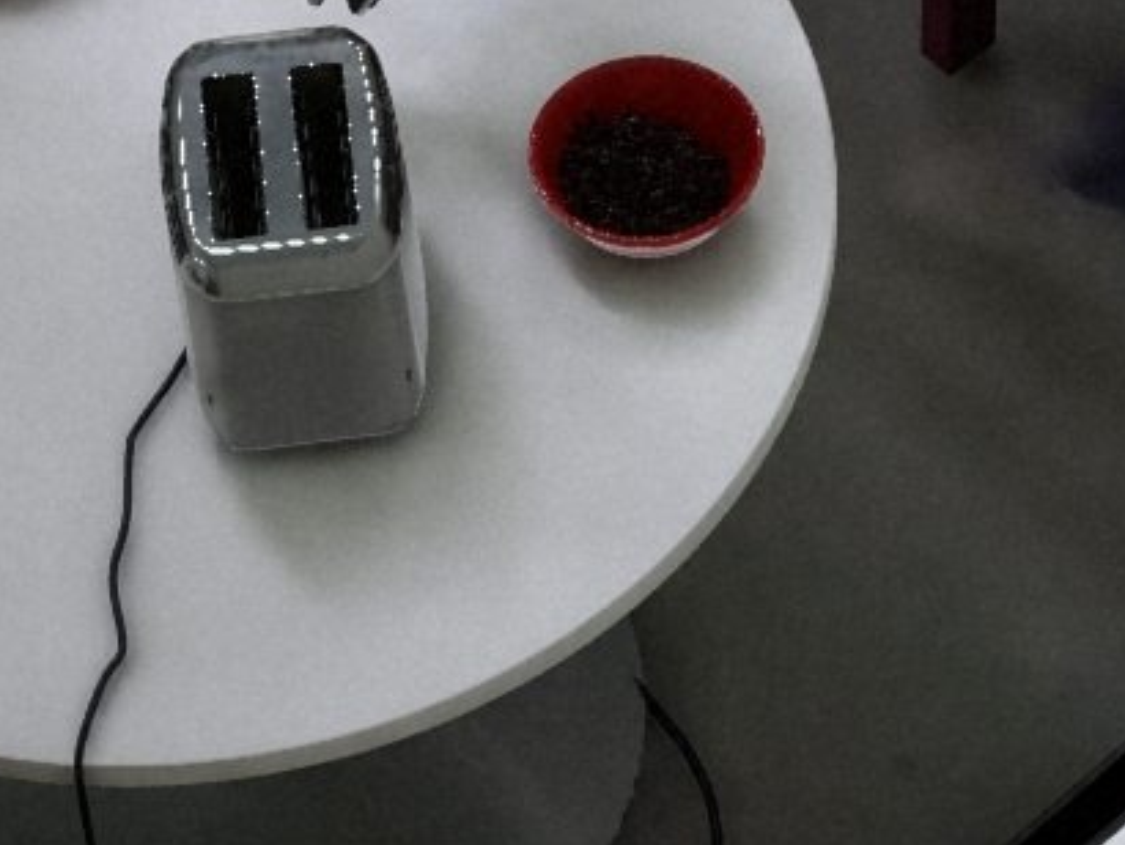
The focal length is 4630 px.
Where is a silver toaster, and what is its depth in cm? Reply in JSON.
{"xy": [316, 209], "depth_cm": 314.1}
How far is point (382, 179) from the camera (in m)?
3.029
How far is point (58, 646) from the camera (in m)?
3.038
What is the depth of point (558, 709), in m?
3.844
